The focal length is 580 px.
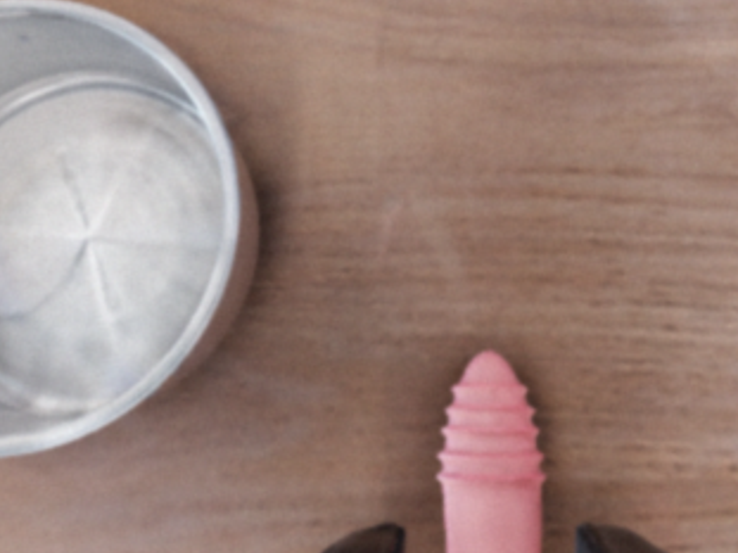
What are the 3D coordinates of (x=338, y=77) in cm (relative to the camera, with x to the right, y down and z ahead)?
(-0.7, -5.4, 15.9)

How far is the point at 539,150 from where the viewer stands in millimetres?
148

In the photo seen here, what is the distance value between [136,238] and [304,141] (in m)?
0.050

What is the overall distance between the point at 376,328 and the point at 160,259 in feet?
0.193

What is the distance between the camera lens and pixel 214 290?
0.127 metres

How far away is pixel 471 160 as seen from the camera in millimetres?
150

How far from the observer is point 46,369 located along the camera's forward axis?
16.2 cm

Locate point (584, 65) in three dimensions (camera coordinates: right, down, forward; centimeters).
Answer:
(5.9, -5.7, 14.8)

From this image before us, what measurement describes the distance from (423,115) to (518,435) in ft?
0.281

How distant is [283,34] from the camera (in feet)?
0.535

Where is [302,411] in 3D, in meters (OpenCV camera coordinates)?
(-0.015, 0.034, 0.151)

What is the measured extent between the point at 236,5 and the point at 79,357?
0.334 ft

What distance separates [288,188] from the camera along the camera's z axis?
0.158 metres

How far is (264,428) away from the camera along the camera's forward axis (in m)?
0.152

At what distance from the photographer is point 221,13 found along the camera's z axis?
16.7 cm

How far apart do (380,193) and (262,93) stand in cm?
4.3

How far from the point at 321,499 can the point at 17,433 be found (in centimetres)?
6.6

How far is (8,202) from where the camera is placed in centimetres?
16.9
